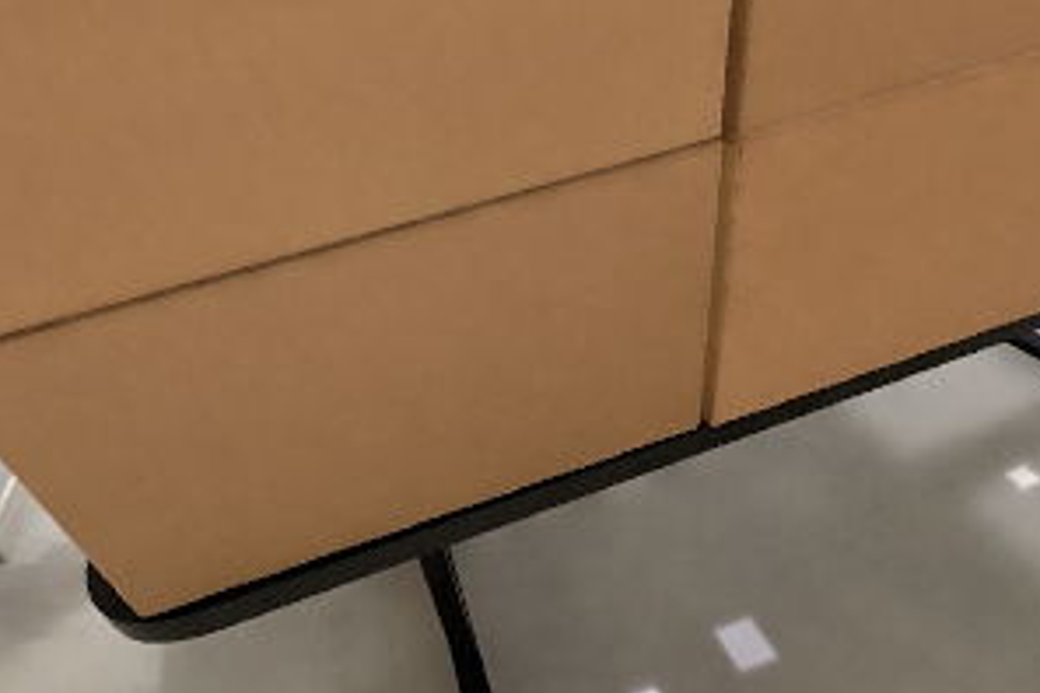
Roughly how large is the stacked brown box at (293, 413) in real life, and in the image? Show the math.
Real span ≈ 36.0 cm
Opposite edges: (25, 488), (710, 299)
Span in the image = √((710 - 25)² + (488 - 299)²) = 711 px
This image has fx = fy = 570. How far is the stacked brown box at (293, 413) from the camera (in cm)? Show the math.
Distance from the camera = focal length × real span / span in the image = 570 × 36.0 / 711 = 28.9 cm
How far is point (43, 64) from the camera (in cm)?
19.0
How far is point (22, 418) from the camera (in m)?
0.251
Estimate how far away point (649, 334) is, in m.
0.320
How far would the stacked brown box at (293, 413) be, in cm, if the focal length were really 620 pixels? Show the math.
Distance from the camera = focal length × real span / span in the image = 620 × 36.0 / 711 = 31.4 cm
